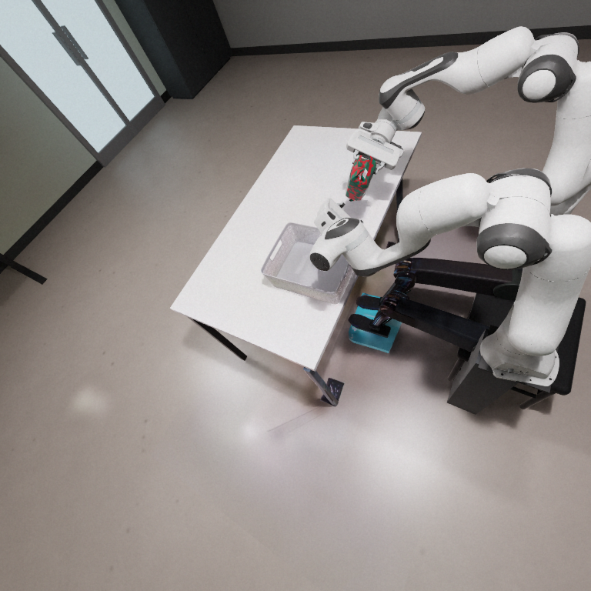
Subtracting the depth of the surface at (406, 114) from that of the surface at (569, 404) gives 45 cm.
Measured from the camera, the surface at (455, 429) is 159 cm away.
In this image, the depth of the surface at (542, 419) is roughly 152 cm.
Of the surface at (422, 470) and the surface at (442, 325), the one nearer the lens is the surface at (442, 325).
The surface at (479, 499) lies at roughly 144 cm from the camera.
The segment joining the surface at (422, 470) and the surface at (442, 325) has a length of 78 cm.
